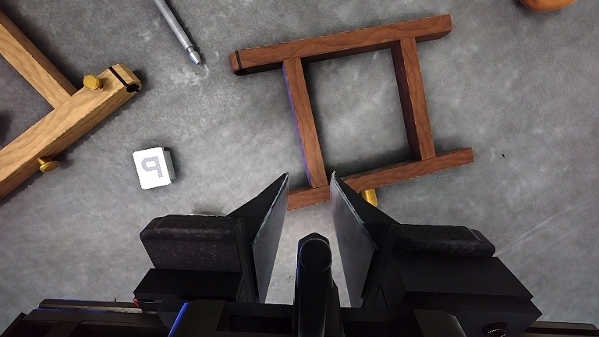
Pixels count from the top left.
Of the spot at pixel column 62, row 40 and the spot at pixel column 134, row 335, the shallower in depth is the spot at pixel column 134, row 335.
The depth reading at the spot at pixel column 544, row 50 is 22 centimeters.
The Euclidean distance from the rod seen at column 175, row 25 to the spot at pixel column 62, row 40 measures 9 centimeters.
